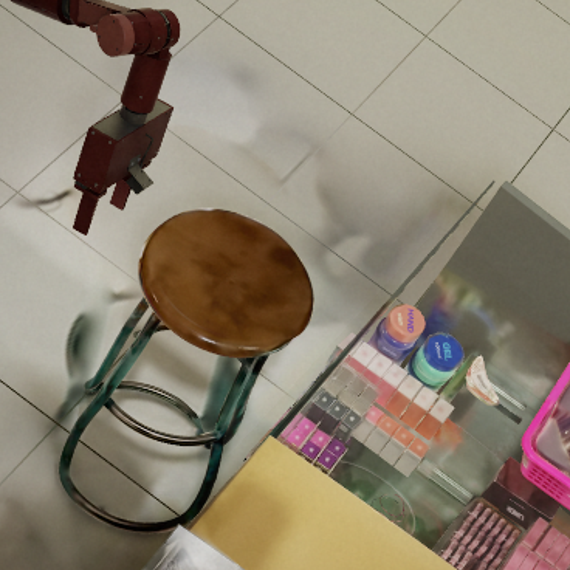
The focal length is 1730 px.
<question>For this image, determine the depth of the round wooden stool at (203, 291). Tell me briefly.</question>
<answer>Roughly 2.72 m.</answer>
<question>For this image, determine the depth of point (180, 291). Tell me briefly.</question>
<answer>Roughly 2.71 m.</answer>
<question>For this image, determine the depth of point (166, 436). Tell me briefly.</question>
<answer>Roughly 2.94 m.</answer>
<question>For this image, determine the depth of point (315, 535). Tell me briefly.</question>
<answer>Roughly 2.23 m.</answer>
<question>For this image, determine the depth of point (282, 457). Tell me briefly.</question>
<answer>Roughly 2.29 m.</answer>
<question>For this image, determine the depth of point (270, 256). Tell me briefly.</question>
<answer>Roughly 2.82 m.</answer>
<question>Depth to point (566, 440), please. Answer in a sentence.</question>
<answer>Point (566, 440) sits about 2.37 m away.</answer>
<question>For this image, determine the depth of point (109, 11). Tell me briefly.</question>
<answer>Estimated at 2.27 m.</answer>
